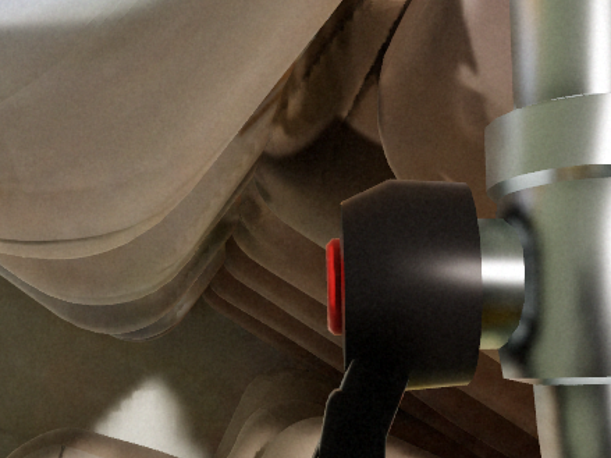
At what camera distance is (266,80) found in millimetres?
203

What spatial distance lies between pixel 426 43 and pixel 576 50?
127 millimetres

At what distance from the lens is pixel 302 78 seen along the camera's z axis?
284 mm

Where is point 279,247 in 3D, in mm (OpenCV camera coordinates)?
(-12, 9, 397)

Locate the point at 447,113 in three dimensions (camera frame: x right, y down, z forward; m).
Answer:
(0.032, -0.026, 0.198)

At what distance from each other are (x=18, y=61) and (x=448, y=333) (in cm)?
7.7

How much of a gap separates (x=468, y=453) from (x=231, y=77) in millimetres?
558

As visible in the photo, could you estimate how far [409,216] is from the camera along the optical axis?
0.073 metres

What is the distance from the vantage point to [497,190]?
0.081 meters

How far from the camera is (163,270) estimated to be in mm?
292

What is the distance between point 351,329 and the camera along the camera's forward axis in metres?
0.073

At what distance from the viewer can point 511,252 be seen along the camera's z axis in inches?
2.96

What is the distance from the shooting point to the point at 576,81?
0.077 m
